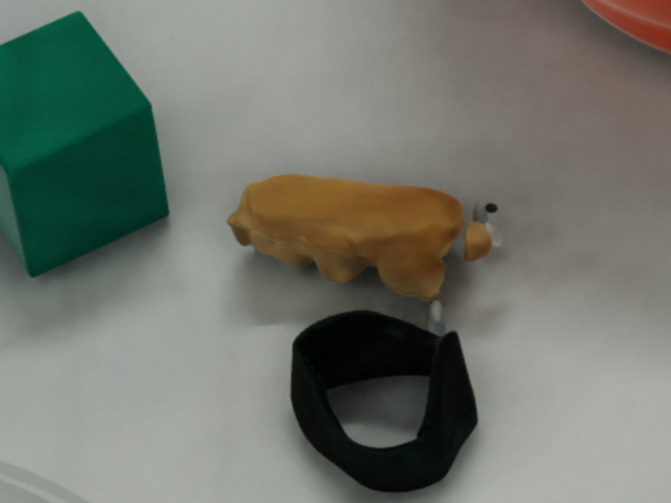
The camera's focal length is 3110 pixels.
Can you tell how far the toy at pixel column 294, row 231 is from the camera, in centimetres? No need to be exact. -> 55 centimetres
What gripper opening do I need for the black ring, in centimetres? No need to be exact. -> 3 centimetres
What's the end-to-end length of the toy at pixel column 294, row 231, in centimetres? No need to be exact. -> 4 centimetres
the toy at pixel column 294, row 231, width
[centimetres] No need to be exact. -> 2 centimetres
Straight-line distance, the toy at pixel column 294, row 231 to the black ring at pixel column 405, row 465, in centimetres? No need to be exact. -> 5 centimetres
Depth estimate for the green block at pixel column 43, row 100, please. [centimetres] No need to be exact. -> 56 centimetres
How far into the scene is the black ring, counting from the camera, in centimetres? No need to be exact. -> 52 centimetres
